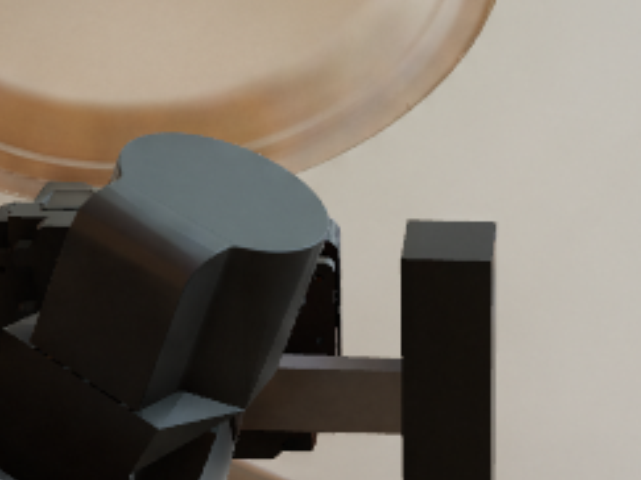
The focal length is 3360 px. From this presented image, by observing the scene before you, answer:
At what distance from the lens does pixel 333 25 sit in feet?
3.528

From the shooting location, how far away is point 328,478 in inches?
43.47

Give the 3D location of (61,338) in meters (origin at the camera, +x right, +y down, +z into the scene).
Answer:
(-0.065, 0.025, 0.841)

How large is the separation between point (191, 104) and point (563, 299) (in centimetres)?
17.0

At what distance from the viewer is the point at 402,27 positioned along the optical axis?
1.086 m

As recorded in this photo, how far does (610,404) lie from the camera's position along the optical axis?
1.128 meters

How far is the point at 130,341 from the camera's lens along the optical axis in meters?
0.830

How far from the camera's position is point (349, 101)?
107.1 centimetres

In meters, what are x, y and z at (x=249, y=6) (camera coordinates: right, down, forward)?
(-0.023, -0.076, 1.086)

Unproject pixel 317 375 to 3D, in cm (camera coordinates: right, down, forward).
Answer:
(-0.1, 3.8, 93.3)

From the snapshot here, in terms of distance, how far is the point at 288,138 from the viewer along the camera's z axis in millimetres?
1063

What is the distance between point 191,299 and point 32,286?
15.3cm

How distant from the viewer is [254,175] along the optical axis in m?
0.869

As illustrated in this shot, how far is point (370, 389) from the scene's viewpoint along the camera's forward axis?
3.061ft
